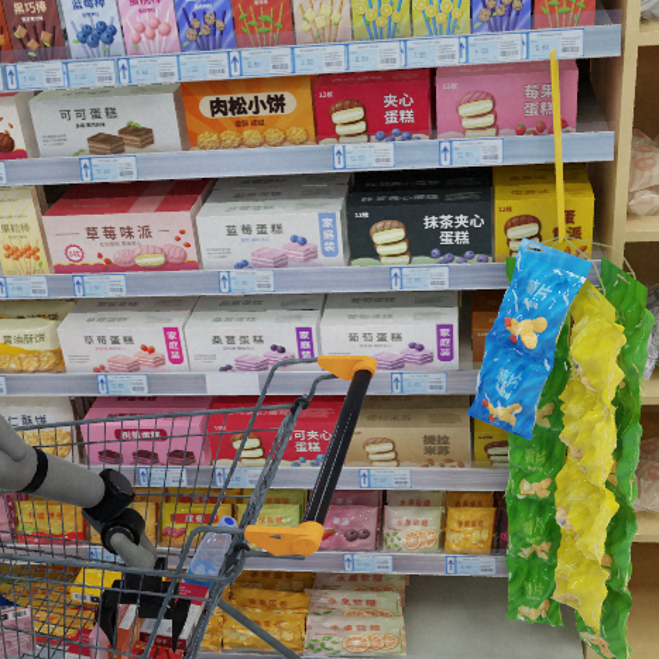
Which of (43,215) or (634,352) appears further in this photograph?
(43,215)

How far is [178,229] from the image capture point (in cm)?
164.2

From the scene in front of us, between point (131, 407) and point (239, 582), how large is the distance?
1.566ft

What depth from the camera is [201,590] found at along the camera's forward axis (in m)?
1.760

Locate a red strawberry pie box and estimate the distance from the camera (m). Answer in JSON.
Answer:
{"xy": [151, 236], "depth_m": 1.654}

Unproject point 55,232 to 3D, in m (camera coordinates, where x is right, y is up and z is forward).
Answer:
(-0.453, 0.161, 1.672)

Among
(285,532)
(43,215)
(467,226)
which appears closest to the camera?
(285,532)

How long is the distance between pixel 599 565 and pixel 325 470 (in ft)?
1.814

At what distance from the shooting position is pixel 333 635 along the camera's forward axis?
6.457ft

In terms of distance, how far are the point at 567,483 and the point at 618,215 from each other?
0.436 meters

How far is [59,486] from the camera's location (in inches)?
53.47

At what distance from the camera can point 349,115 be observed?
1.525 meters

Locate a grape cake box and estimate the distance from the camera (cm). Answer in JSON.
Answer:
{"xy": [436, 326], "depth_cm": 167.0}

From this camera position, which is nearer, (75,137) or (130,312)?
(75,137)

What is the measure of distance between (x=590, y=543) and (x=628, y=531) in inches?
2.96

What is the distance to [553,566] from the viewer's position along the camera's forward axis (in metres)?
1.797

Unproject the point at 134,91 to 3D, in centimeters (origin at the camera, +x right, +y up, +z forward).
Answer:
(-30.0, 36.7, 157.2)

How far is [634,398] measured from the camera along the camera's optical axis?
5.034 ft

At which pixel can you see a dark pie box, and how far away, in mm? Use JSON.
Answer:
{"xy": [438, 233], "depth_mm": 1595}

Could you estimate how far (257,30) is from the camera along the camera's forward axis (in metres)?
1.484
